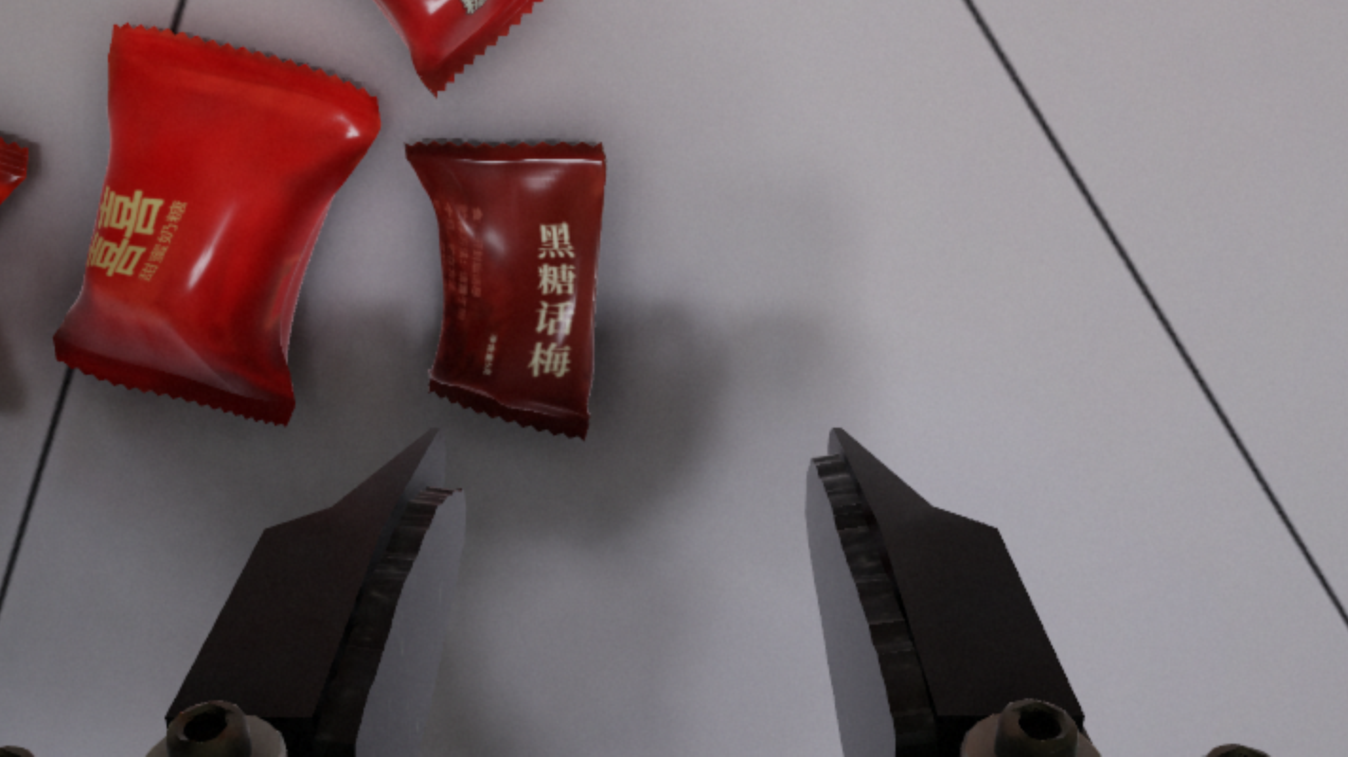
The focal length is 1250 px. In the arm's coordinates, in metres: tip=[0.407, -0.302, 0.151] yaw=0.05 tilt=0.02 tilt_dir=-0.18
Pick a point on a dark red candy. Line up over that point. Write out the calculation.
Dark red candy: pixel (514, 231)
Where the gripper would land: (633, 232)
Gap right in the image: about -0.020 m
Gap up in the image: about 0.005 m
Image right, in the arm's axes = (cos(yaw), sin(yaw)) = (cos(0.05), sin(0.05)) = (0.999, 0.050)
Image up, in the arm's axes = (-sin(yaw), cos(yaw)) = (-0.050, 0.999)
Move = gap right * image right + gap up * image up = -0.020 * (0.999, 0.050) + 0.005 * (-0.050, 0.999) = (-0.020, 0.004) m
New position = tip + move = (0.407, -0.302) + (-0.020, 0.004) = (0.387, -0.298) m
Distance to move = sqrt((-0.020)^2 + 0.004^2) = 0.02040 m
Lined up before the move (within 0.02 m)? 0.02040 >= 0.02, so no
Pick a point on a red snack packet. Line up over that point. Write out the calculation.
Red snack packet: pixel (159, 318)
Where the gripper would land: (633, 232)
Gap right in the image: about -0.075 m
Gap up in the image: about -0.004 m
Image right, in the arm's axes = (cos(yaw), sin(yaw)) = (cos(0.05), sin(0.05)) = (0.999, 0.050)
Image up, in the arm's axes = (-sin(yaw), cos(yaw)) = (-0.050, 0.999)
Move = gap right * image right + gap up * image up = -0.075 * (0.999, 0.050) + (-0.004) * (-0.050, 0.999) = (-0.075, -0.008) m
New position = tip + move = (0.407, -0.302) + (-0.075, -0.008) = (0.332, -0.310) m
Distance to move = sqrt((-0.075)^2 + (-0.008)^2) = 0.075 m
Lined up before the move (within 0.02 m)? 0.075 >= 0.02, so no
